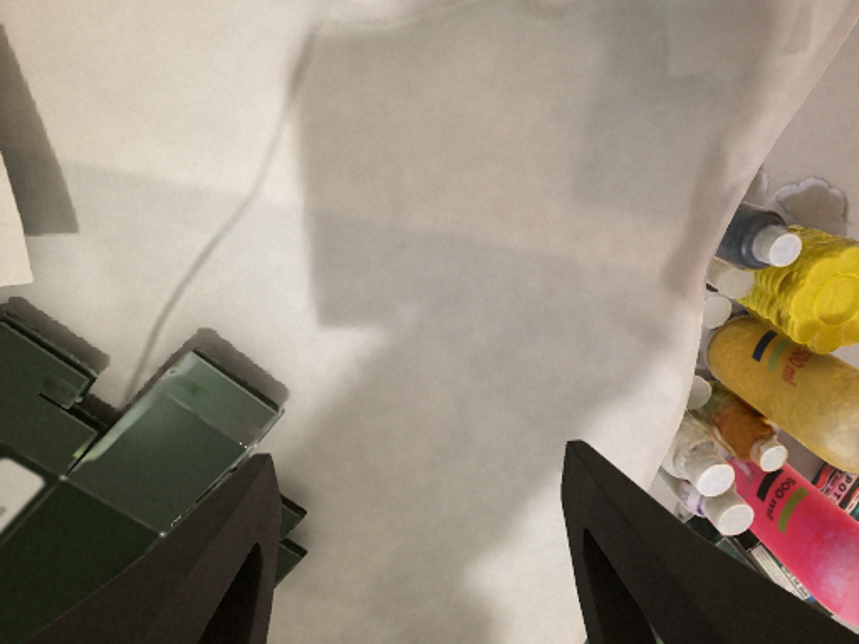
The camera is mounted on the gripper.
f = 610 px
Aligning with the spot at pixel (817, 4). Lateral correction? Vertical correction?
A. right by 4in and up by 3in
B. right by 4in and down by 3in
C. left by 4in and down by 3in
D. left by 4in and up by 3in

A

Along the line the hand is pointing, how far ahead of the fingertips does the flattened printed cartons at pixel (37, 336) lie? No need to be exact.

2in

left shift needed to align gripper with the spot at pixel (267, 304)?
A. Yes
B. No

A

from the fingertips, is the spot at pixel (339, 249) under 5.6in away
A. No
B. Yes

B

which way to nudge the arm for the flattened printed cartons at pixel (37, 336), left or right
A. right
B. left

B

if the hand moves 5in straight ahead, does it still fall short of the spot at pixel (817, 4)
A. No
B. Yes

A

